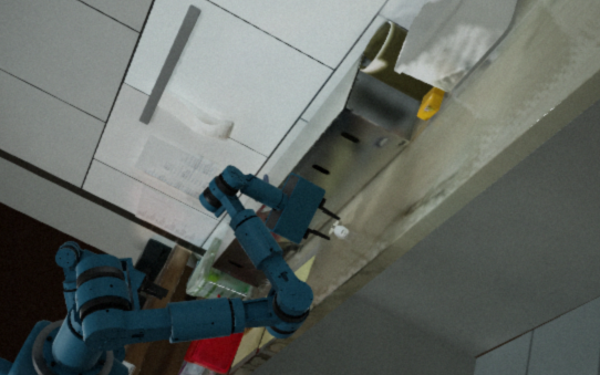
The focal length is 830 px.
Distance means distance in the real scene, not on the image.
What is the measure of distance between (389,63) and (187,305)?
0.68m

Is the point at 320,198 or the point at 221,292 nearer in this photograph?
the point at 320,198

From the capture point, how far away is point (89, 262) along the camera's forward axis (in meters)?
1.69

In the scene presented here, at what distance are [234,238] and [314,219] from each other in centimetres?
32.8

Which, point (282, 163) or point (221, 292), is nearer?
point (282, 163)

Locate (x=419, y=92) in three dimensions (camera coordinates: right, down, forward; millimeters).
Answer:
(265, -212, 1841)

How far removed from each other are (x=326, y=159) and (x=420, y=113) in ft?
1.00

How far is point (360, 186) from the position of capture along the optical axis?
2.04 meters

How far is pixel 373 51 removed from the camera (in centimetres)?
191.6

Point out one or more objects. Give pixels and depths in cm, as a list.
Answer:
- yellow filled dough sheet (256, 333): 236.3 cm
- yellow sponge (426, 107): 176.2 cm

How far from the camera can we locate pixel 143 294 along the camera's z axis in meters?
3.07

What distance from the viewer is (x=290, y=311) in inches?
66.85

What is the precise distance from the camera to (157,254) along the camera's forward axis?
119.52 inches

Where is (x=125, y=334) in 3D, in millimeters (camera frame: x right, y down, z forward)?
(-344, 291, 1638)

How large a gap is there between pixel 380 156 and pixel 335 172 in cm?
14.6

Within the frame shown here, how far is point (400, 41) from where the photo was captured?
1805mm

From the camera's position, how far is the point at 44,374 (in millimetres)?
1762

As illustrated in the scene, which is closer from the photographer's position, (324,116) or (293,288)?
(293,288)
